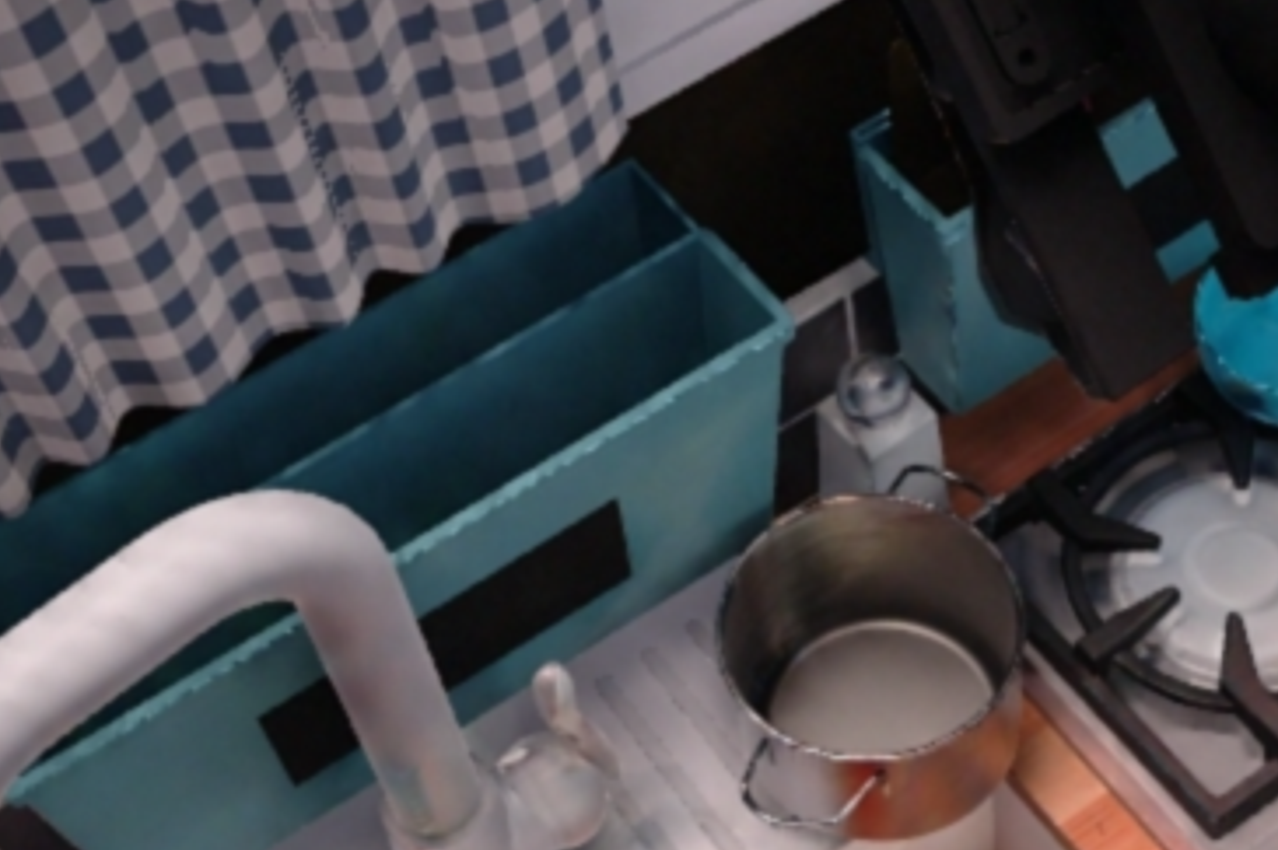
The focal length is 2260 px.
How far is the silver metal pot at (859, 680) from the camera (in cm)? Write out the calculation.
Physical size ≈ 10.8 cm
Opposite edges: (847, 496), (906, 839)
Size in the image = √((906 − 847)² + (839 − 496)²) = 348 px
Depth = focal length × physical size ÷ size in the image = 2260 × 10.8 ÷ 348 = 70.1 cm
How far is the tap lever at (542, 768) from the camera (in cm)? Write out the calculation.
Physical size ≈ 3.1 cm
Opposite edges: (511, 789), (598, 731)
Size in the image = √((598 − 511)² + (789 − 731)²) = 105 px
Depth = focal length × physical size ÷ size in the image = 2260 × 3.1 ÷ 105 = 66.7 cm
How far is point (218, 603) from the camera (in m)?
0.516
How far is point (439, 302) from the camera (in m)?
0.663
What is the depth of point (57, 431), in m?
0.547
